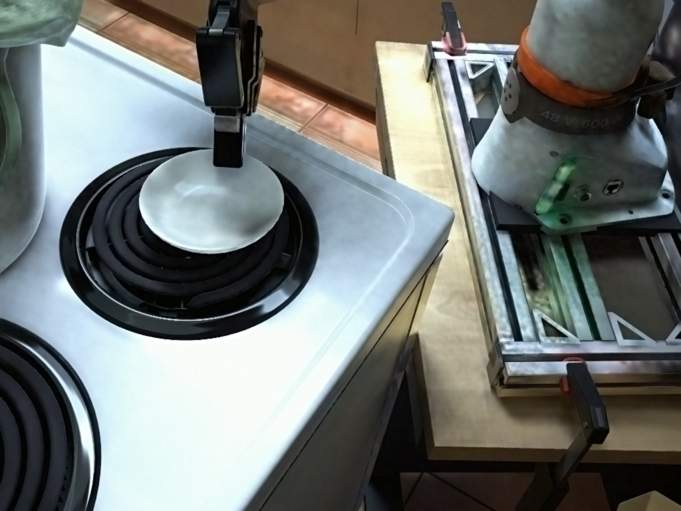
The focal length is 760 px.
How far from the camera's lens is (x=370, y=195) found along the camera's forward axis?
625mm

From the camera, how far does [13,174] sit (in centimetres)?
49.1

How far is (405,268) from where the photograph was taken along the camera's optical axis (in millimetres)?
572

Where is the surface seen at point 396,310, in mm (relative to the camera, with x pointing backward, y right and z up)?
(-578, 42, -42)

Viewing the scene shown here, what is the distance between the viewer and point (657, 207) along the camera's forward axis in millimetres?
824

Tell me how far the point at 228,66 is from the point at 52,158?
189 mm

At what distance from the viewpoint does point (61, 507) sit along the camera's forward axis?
442mm

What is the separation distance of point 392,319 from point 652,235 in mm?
385

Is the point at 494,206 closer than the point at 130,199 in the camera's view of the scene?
No

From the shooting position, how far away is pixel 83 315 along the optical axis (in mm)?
519

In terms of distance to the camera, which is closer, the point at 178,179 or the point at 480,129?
the point at 178,179

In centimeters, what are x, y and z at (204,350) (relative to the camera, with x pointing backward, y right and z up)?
(-51.2, -9.1, -6.4)

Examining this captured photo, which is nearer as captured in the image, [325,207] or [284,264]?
[284,264]

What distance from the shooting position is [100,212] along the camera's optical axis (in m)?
0.57

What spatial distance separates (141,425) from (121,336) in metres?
0.07

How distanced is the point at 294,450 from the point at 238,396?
0.05 metres

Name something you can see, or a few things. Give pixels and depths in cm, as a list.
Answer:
- small white dish [203,191]: 57.0 cm

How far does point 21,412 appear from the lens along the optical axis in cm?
45.7
